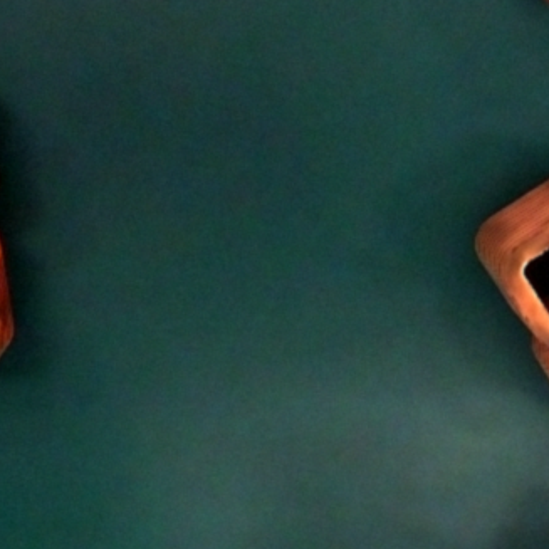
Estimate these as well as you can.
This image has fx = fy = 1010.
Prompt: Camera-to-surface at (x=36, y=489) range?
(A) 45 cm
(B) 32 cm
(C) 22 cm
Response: C

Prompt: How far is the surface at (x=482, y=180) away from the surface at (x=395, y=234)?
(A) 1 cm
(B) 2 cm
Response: B

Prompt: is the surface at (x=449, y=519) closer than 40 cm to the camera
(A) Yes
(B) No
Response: A

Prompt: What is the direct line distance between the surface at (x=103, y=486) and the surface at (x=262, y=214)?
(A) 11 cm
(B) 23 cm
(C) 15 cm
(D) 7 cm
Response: D

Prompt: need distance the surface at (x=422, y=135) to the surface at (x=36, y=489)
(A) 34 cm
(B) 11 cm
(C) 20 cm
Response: B

